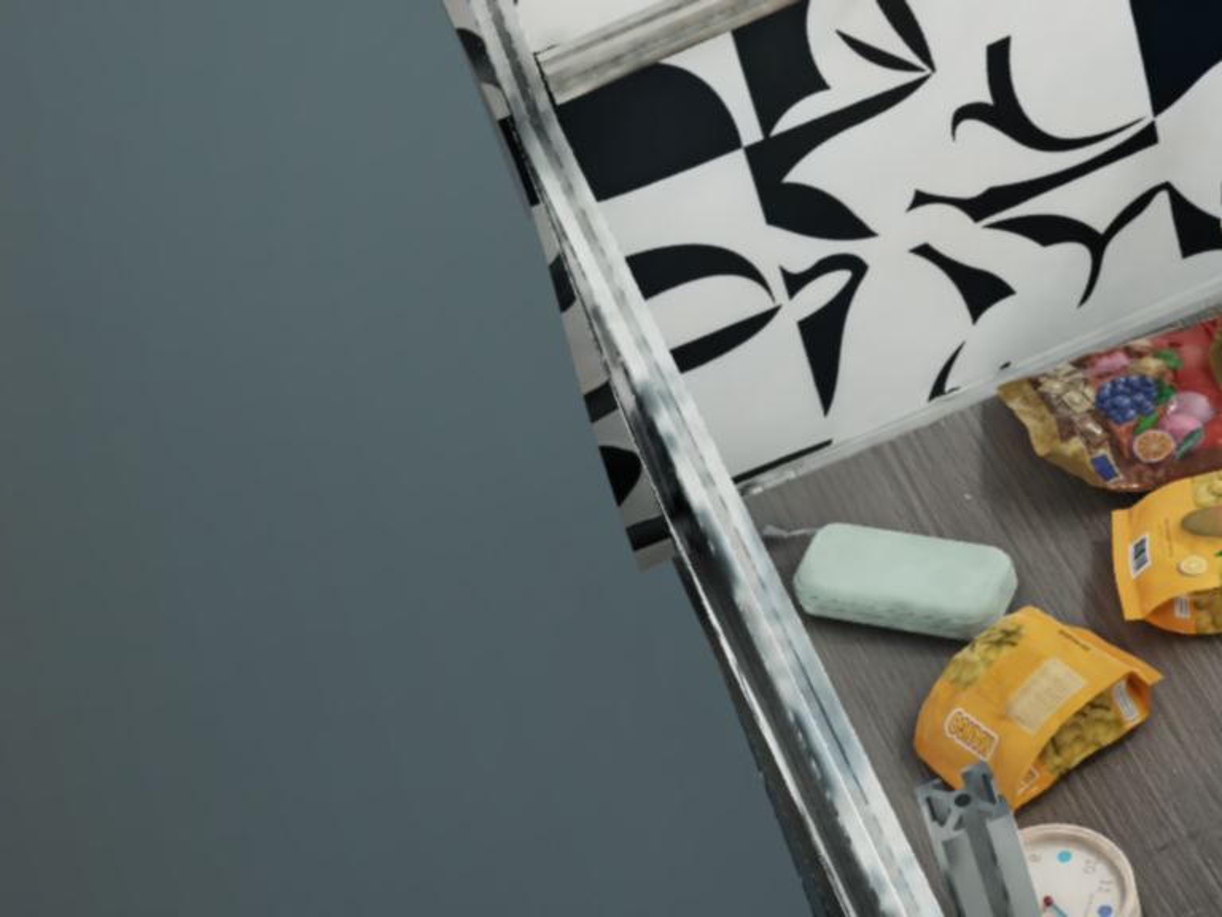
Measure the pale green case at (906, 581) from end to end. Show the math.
True span ~ 17.0 cm
Opposite edges: (800, 563), (1011, 599)
Span in pixels = sqrt((1011 - 800)**2 + (599 - 563)**2) = 214 px
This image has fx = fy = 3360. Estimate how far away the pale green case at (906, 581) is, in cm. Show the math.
Depth = focal length * true span / span in pixels = 3360 * 17.0 / 214 = 266.9 cm
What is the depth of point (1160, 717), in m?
2.490
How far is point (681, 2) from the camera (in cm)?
250.7
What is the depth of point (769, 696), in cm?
271.8
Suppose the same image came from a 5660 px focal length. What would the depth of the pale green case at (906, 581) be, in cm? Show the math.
Depth = focal length * true span / span in pixels = 5660 * 17.0 / 214 = 449.6 cm
